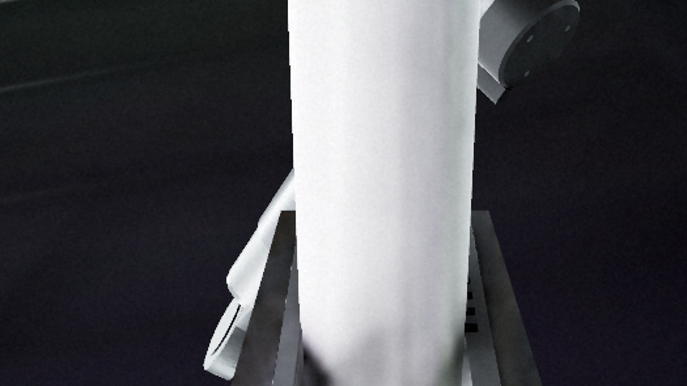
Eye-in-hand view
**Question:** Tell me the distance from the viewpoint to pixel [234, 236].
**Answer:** 4.0 ft

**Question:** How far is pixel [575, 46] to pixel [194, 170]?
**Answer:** 2.0 ft

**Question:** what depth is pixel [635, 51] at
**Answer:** 4.1 ft

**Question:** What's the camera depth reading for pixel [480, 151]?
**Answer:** 4.0 ft

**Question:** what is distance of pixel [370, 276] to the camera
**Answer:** 0.4 ft

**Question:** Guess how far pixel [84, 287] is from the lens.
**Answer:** 4.1 ft

